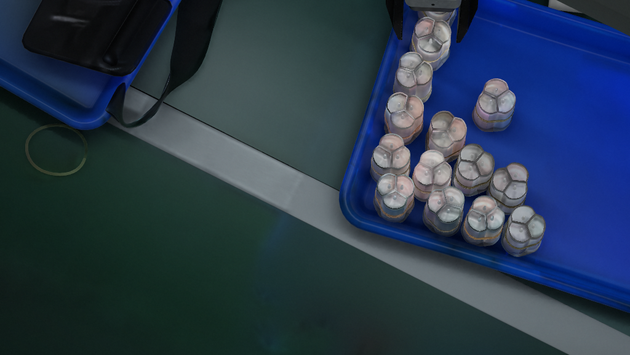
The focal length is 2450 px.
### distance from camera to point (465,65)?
2.30 m

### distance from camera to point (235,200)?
2.29 m

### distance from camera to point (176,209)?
2.28 m

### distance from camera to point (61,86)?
2.30 m

